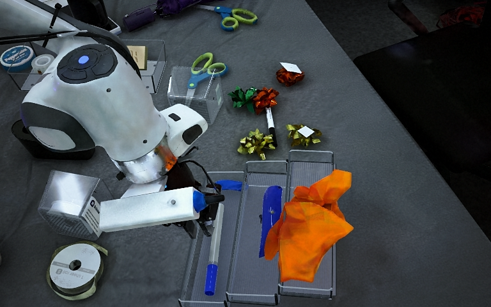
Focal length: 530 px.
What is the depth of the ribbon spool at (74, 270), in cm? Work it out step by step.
True span ~ 10.5 cm
Opposite edges: (64, 298), (86, 240)
Span in pixels = sqrt((86 - 64)**2 + (298 - 240)**2) = 62 px
Depth = focal length * true span / span in pixels = 530 * 10.5 / 62 = 89.8 cm
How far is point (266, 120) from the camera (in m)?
1.080
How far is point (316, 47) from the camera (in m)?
1.230
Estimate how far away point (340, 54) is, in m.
1.208
